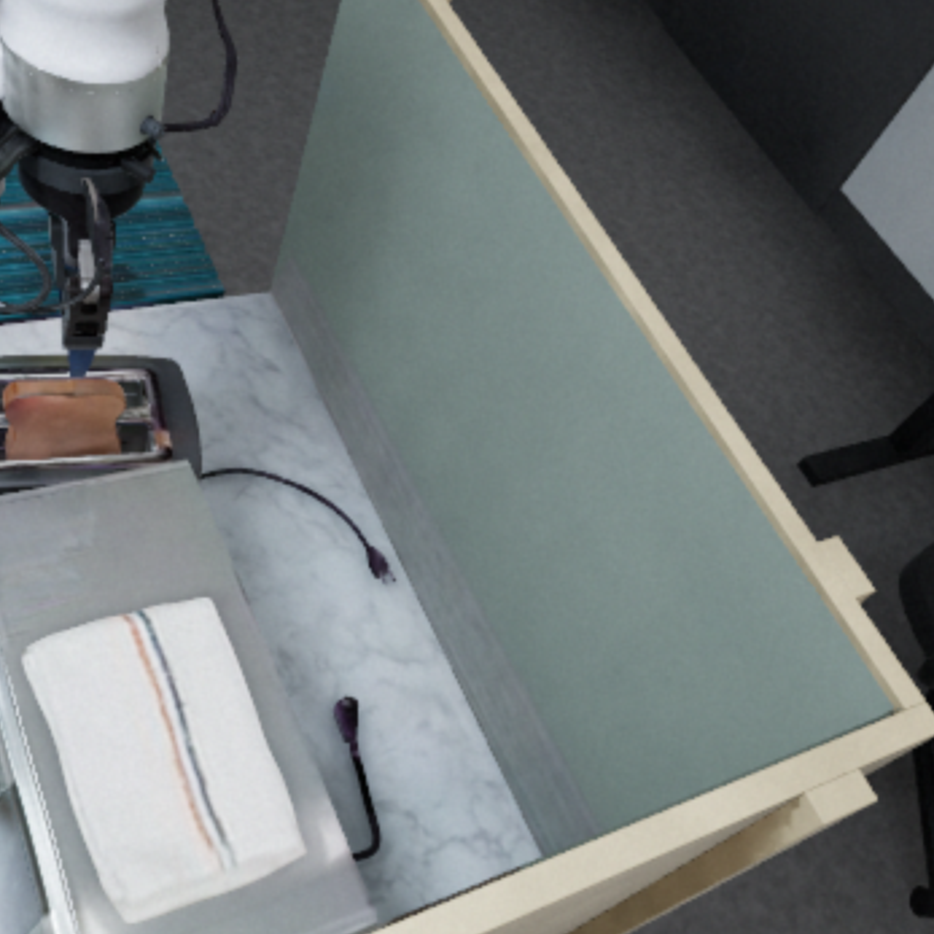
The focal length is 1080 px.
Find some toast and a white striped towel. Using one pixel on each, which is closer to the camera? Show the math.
Toast: pixel (49, 410), depth ≈ 82.0 cm
White striped towel: pixel (141, 676), depth ≈ 74.5 cm
Compare the depths: 74.5 < 82.0
Answer: white striped towel
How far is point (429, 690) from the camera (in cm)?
105.2
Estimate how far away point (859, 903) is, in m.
2.022
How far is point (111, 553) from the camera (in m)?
0.799
